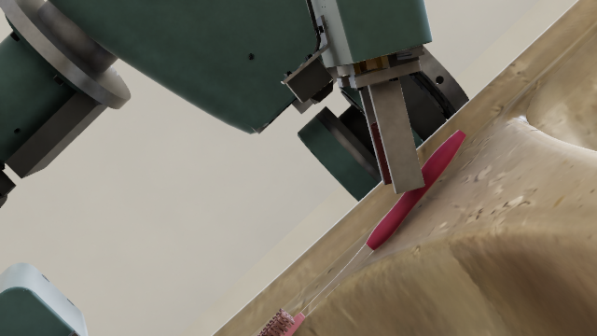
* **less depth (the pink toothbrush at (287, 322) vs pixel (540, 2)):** pink toothbrush at (287, 322)
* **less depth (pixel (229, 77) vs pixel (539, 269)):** pixel (539, 269)
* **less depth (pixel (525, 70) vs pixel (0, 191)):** pixel (525, 70)
